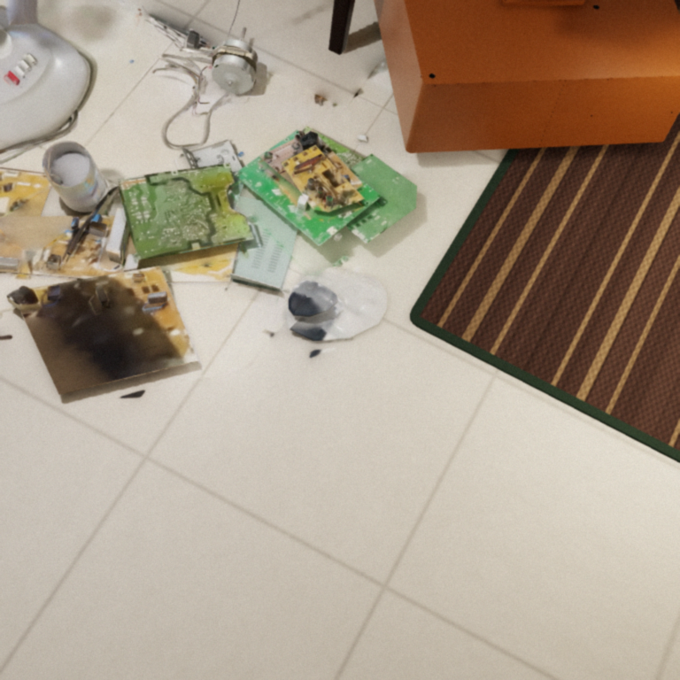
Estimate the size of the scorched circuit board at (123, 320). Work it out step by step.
Physical span ≈ 26.2 cm
Opposite edges: (34, 342), (177, 307)
Apparent span = √((177 - 34)² + (342 - 307)²) = 147 px
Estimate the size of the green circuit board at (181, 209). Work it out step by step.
Physical span ≈ 20.0 cm
Opposite edges: (126, 220), (228, 201)
Apparent span = √((228 - 126)² + (220 - 201)²) = 104 px
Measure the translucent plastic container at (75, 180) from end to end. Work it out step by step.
Physical span ≈ 14.3 cm
Opposite edges: (52, 145), (97, 205)
Apparent span = √((97 - 52)² + (205 - 145)²) = 75 px
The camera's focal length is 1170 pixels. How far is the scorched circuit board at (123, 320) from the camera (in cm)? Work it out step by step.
Depth = focal length × physical span / apparent span = 1170 × 26.2 / 147 = 208.5 cm
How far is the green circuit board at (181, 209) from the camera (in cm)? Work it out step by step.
Depth = focal length × physical span / apparent span = 1170 × 20.0 / 104 = 225.0 cm
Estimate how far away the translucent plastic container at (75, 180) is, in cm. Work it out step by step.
Depth = focal length × physical span / apparent span = 1170 × 14.3 / 75 = 223.1 cm
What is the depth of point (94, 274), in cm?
220.4
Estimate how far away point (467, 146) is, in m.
2.381
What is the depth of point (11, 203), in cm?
226.7
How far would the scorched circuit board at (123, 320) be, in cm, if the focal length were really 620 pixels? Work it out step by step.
Depth = focal length × physical span / apparent span = 620 × 26.2 / 147 = 110.5 cm
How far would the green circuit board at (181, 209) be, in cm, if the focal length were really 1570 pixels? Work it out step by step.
Depth = focal length × physical span / apparent span = 1570 × 20.0 / 104 = 301.9 cm
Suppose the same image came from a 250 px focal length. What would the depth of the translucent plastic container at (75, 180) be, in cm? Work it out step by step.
Depth = focal length × physical span / apparent span = 250 × 14.3 / 75 = 47.7 cm
